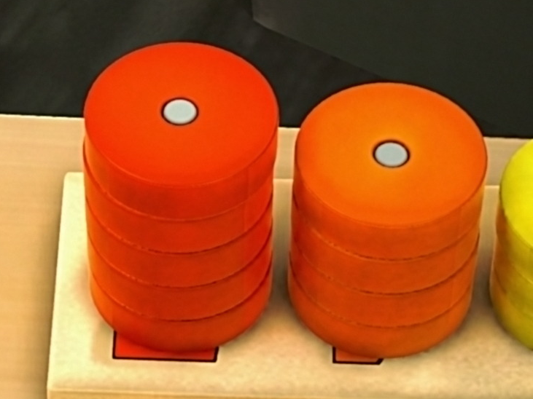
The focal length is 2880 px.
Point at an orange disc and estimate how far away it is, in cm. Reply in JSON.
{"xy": [456, 145], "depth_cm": 55.8}
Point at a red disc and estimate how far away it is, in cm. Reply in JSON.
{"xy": [212, 156], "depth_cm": 54.4}
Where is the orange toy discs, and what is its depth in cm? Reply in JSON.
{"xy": [424, 334], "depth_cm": 57.2}
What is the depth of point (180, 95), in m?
0.56
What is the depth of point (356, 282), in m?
0.56
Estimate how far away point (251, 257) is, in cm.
56.6
